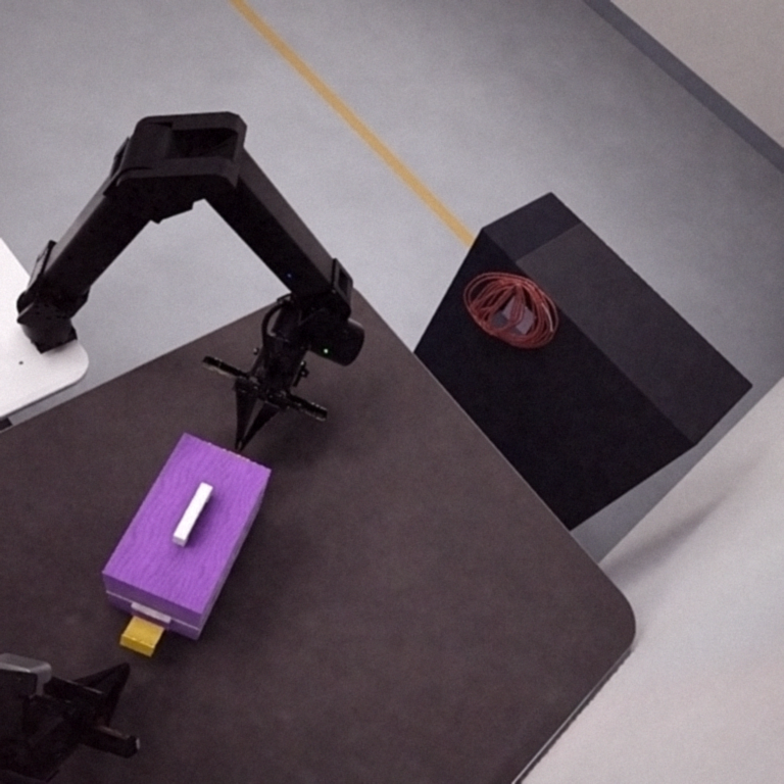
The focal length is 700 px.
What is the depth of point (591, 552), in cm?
189.7
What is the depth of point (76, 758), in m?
0.727
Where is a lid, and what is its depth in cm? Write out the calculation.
Position in the image: (189, 520)
Opposite edges: (144, 613), (223, 449)
Size in pixels = √((223 − 144)² + (613 − 449)²) = 182 px
Actual size ≈ 19.4 cm
Distance from the camera = focal length × actual size / size in pixels = 700 × 19.4 / 182 = 74.6 cm
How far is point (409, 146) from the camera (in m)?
2.537
